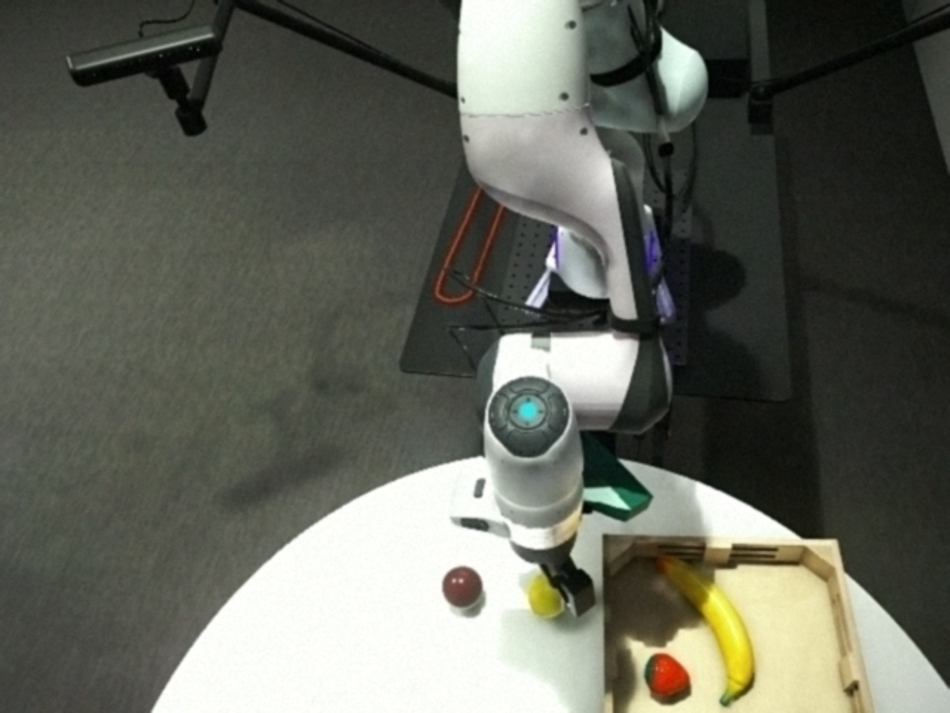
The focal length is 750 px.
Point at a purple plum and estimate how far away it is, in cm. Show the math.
Pixel: (465, 594)
Edge pixels: (463, 566), (463, 608)
Apparent size = 608 - 566 = 42 px
Physical size ~ 5.1 cm
Distance = focal length * physical size / apparent size = 750 * 5.1 / 42 = 91.1 cm
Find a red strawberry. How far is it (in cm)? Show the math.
Pixel: (671, 673)
Edge pixels: (650, 689), (678, 661)
Apparent size = sqrt((678 - 650)**2 + (689 - 661)**2) = 40 px
Physical size ~ 4.5 cm
Distance = focal length * physical size / apparent size = 750 * 4.5 / 40 = 84.4 cm
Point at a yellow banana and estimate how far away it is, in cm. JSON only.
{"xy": [720, 618], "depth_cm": 88.6}
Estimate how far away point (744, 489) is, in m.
1.818
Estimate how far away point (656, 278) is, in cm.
80.5
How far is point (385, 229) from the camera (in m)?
2.589
